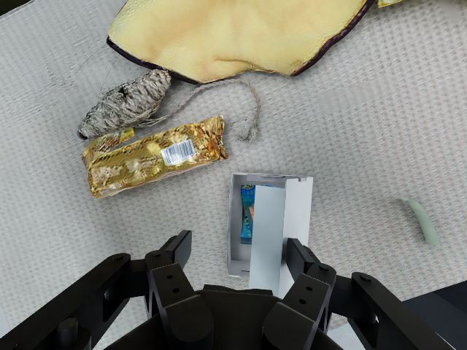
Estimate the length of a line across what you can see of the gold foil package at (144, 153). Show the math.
Real span ≈ 17.6 cm
Edge pixels: (86, 172), (223, 128)
Span in pixels = sqrt((223 - 86)^2 + (172 - 128)^2) = 144 px
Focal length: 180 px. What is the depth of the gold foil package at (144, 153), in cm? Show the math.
Depth = focal length * real span / span in pixels = 180 * 17.6 / 144 = 22.0 cm
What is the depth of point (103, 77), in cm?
26.0
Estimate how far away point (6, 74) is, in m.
0.270
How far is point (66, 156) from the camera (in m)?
0.267
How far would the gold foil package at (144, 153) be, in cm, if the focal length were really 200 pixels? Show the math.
Depth = focal length * real span / span in pixels = 200 * 17.6 / 144 = 24.4 cm
